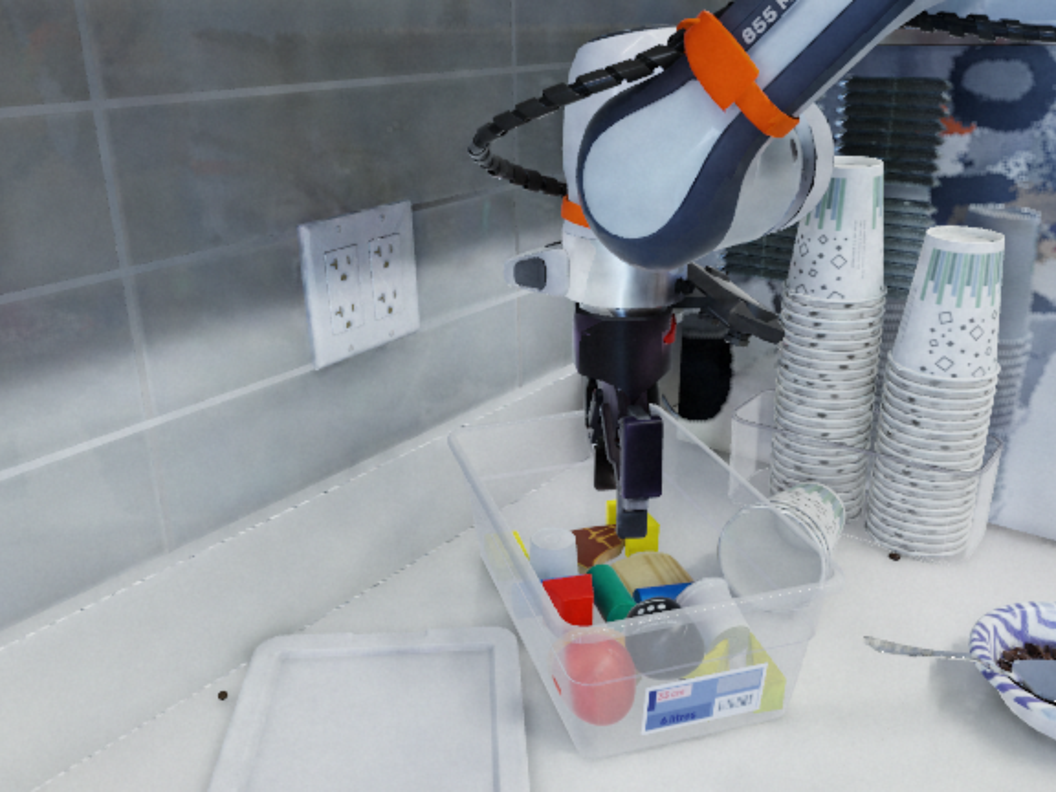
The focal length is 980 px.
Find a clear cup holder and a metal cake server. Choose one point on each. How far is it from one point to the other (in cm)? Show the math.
Clear cup holder: pixel (945, 543), depth ≈ 85.4 cm
Metal cake server: pixel (1027, 673), depth ≈ 67.7 cm
Offset across the image ≈ 6.7 cm
Depth offset = 85.4 - 67.7 = 17.7 cm
Distance = √(offset across the image² + depth offset²) = √(6.7² + 17.7²) = 18.9 cm
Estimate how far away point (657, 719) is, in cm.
64.3
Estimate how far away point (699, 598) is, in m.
0.741
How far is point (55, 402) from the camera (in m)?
0.609
